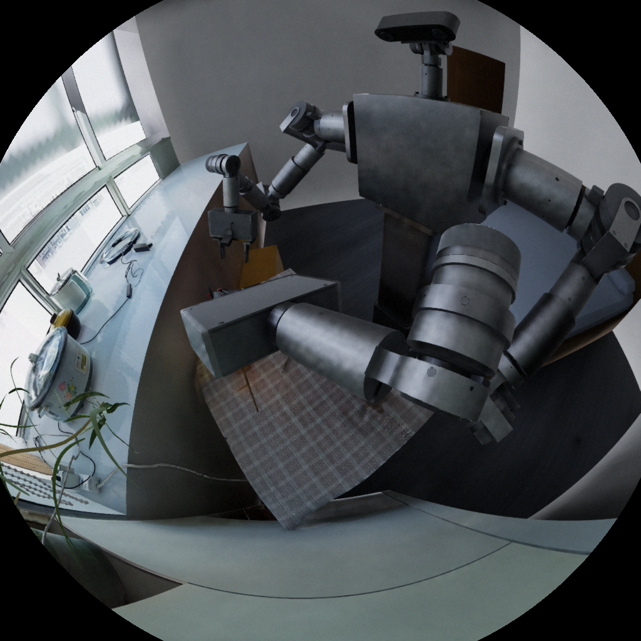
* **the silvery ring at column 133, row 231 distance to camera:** 101.2 cm
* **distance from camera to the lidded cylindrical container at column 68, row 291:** 64.5 cm
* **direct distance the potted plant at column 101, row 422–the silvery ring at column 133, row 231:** 126.8 cm
